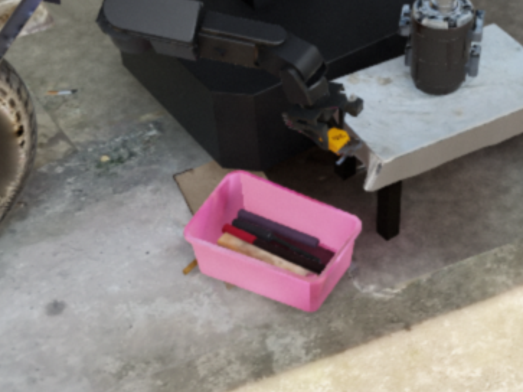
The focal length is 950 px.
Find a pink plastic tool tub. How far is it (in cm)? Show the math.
Pixel: (323, 218)
Edges: (197, 211), (345, 271)
Span in the image = sqrt((345 - 197)**2 + (271 - 211)**2) = 160 px
True span ~ 31.5 cm
Depth = focal length * true span / span in the image = 950 * 31.5 / 160 = 187.0 cm
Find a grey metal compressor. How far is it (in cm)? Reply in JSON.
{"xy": [445, 54], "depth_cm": 182.5}
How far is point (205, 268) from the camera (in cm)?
189.2
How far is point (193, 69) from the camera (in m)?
1.995
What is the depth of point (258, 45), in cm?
166.9
